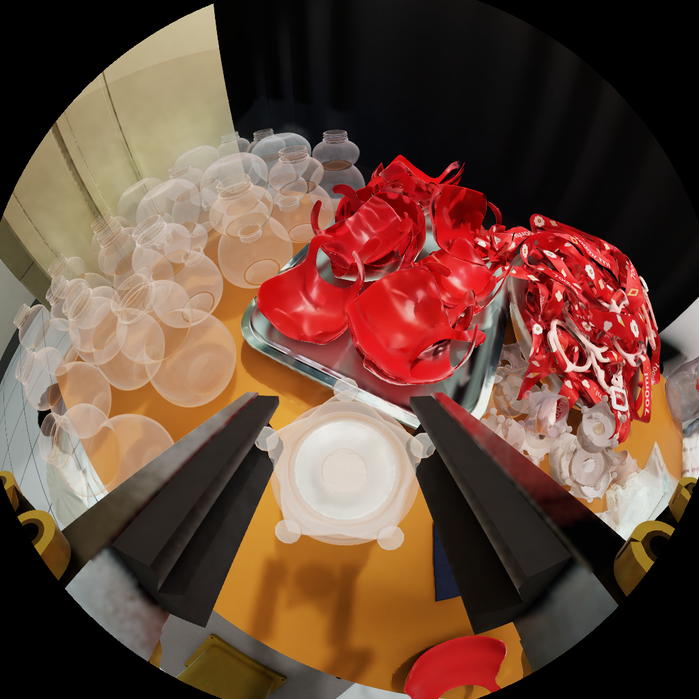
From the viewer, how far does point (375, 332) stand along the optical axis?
23.7 cm

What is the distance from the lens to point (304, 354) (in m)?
0.267

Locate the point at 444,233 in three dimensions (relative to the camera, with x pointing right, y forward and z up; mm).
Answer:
(120, 287, 147)

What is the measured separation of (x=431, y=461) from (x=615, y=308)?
10.62 inches

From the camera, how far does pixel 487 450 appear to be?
4.4cm

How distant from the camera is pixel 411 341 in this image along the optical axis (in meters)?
0.243

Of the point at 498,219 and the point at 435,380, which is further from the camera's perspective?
the point at 498,219

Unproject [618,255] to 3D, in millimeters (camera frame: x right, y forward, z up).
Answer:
(370, 194, 129)

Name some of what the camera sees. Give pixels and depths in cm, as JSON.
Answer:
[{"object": "translucent bottle", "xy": [254, 259], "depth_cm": 26.1}, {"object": "red curved plastic shell", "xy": [450, 214], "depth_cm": 28.1}, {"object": "red lanyard strap", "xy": [612, 325], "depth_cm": 15.3}]

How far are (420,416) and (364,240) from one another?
0.282 meters

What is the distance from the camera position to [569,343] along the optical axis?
19.7 centimetres

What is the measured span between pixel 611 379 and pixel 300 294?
14.45 inches

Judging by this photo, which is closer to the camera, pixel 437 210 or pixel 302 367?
pixel 302 367

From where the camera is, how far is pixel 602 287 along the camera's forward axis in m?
0.178

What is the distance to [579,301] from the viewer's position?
21.3 centimetres

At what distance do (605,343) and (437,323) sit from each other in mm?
191

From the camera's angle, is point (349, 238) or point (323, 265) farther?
point (323, 265)

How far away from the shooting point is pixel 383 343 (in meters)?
0.234
